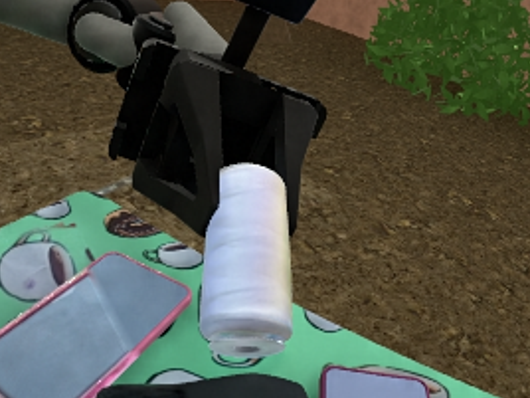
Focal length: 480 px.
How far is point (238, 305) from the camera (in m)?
0.135
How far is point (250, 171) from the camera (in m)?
0.166
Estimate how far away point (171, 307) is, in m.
0.334
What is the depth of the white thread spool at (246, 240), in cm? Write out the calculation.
Actual size ~ 6.5 cm
Endpoints: (246, 164), (246, 357)
Size in pixels = 357 - 164 = 193 px
Distance = focal length * actual size / size in pixels = 480 * 6.5 / 193 = 16.2 cm
